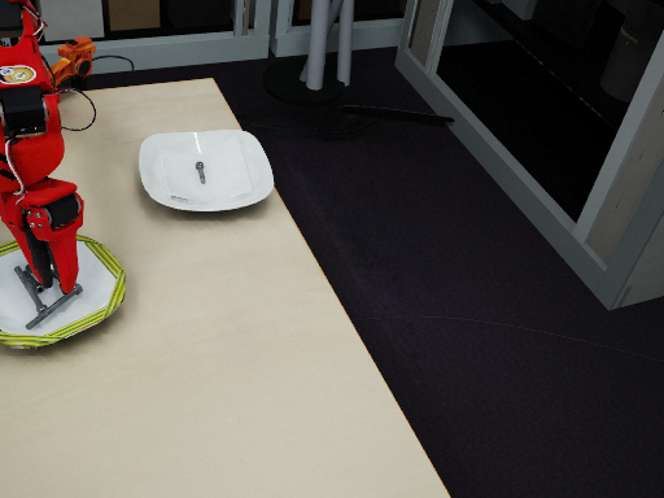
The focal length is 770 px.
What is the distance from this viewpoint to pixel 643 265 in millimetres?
1809

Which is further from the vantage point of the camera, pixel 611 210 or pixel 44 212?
pixel 611 210

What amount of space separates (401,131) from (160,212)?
5.255ft

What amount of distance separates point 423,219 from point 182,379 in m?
1.440

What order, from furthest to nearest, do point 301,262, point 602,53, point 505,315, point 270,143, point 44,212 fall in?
1. point 270,143
2. point 602,53
3. point 505,315
4. point 301,262
5. point 44,212

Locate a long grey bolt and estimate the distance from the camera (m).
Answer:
(66,297), 0.720 m

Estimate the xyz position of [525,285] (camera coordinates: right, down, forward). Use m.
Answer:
(0.485, 0.093, 1.923)

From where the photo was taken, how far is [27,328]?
27.08 inches

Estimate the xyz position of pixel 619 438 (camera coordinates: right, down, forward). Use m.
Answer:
(0.602, 0.398, 1.611)

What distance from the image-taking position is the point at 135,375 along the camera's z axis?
2.253 feet

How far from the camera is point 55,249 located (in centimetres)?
67.7

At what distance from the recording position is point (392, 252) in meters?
1.953

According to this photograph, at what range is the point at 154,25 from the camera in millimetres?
2461

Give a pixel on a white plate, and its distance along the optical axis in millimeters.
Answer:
(149, 177), 858 millimeters

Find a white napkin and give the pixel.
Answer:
(235, 178)

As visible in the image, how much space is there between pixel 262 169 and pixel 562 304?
1.209m

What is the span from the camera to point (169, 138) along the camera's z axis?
91.1cm

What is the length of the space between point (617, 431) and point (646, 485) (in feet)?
0.420

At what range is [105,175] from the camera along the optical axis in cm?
88.6

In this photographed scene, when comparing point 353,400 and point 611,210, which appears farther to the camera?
point 611,210
